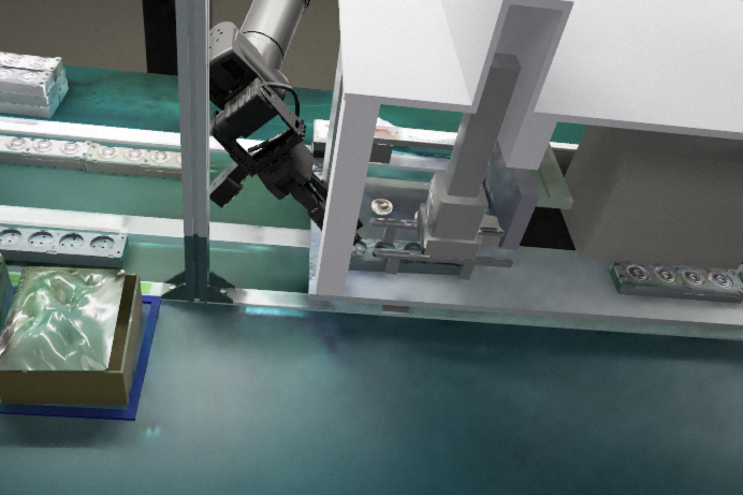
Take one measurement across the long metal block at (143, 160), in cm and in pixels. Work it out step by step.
True size ≈ 16.0 cm
Edges: (87, 156), (179, 164)
Size in the image = √((179 - 87)² + (164 - 156)²) = 92 px
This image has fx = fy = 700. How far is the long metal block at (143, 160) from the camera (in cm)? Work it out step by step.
Depth = focal length × true size / size in the image = 700 × 16.0 / 92 = 121.7 cm
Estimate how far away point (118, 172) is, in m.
1.239
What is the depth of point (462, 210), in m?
0.925
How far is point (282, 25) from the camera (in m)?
1.019
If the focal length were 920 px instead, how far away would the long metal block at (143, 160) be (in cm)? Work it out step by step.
Depth = focal length × true size / size in the image = 920 × 16.0 / 92 = 160.0 cm
